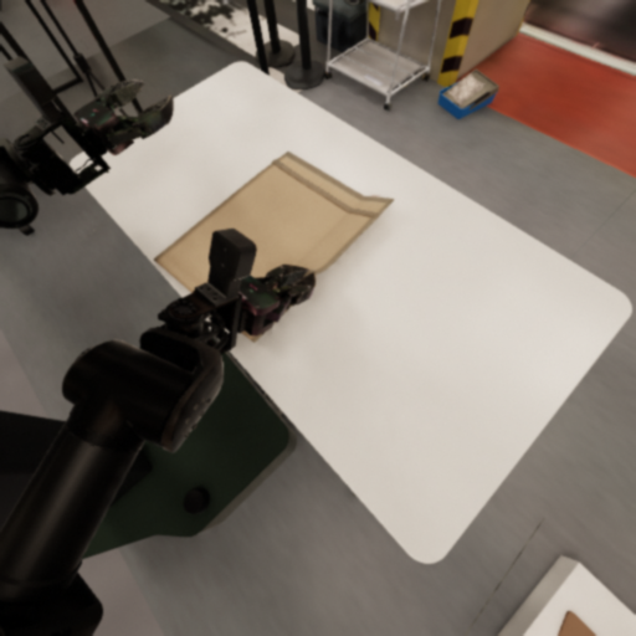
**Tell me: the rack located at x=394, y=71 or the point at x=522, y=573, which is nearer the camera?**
The point at x=522, y=573

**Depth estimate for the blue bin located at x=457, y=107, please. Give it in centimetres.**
194.9 cm

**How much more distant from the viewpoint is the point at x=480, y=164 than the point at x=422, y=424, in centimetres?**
129.7 cm

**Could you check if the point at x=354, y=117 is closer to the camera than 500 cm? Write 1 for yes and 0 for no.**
1

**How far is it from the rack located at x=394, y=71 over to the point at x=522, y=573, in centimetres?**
240.8 cm

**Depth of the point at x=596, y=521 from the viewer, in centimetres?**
111.3 cm

